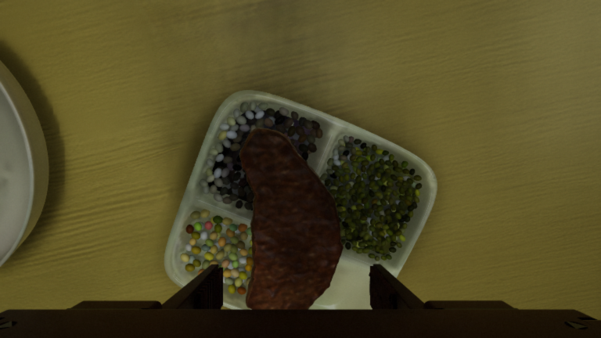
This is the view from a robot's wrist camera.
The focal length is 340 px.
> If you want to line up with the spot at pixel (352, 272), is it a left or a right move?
Right
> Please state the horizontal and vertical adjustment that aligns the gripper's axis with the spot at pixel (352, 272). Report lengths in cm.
Right by 4.3 centimetres, down by 1.8 centimetres
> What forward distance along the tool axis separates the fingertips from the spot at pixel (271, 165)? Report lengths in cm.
2.8 centimetres
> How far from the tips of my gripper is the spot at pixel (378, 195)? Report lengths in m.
0.091 metres
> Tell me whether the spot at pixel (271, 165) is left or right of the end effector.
Left
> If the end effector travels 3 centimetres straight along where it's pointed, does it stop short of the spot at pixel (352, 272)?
Yes
